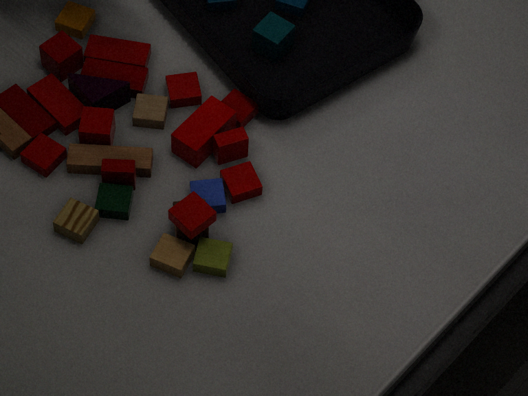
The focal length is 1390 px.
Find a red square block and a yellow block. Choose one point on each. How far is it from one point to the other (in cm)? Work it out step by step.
Red square block: at (241, 178), depth ~ 123.3 cm
Yellow block: at (71, 20), depth ~ 132.7 cm
Gap across the image ~ 22.3 cm
Depth gap = 132.7 - 123.3 = 9.4 cm
Total distance = sqrt(gap across the image**2 + depth gap**2) = sqrt(22.3**2 + 9.4**2) = 24.2 cm
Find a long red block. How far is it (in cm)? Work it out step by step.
Location: (214, 119)
Edges: (178, 156), (228, 106)
Apparent span = sqrt((228 - 178)**2 + (156 - 106)**2) = 71 px
Real span ~ 6.4 cm
Depth = focal length * real span / apparent span = 1390 * 6.4 / 71 = 125.3 cm
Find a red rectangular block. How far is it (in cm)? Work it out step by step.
Location: (141, 58)
Edges: (85, 48), (151, 53)
Apparent span = sqrt((151 - 85)**2 + (53 - 48)**2) = 66 px
Real span ~ 6.2 cm
Depth = focal length * real span / apparent span = 1390 * 6.2 / 66 = 130.6 cm
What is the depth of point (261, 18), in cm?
135.4
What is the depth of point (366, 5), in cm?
136.8
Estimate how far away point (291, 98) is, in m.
1.254
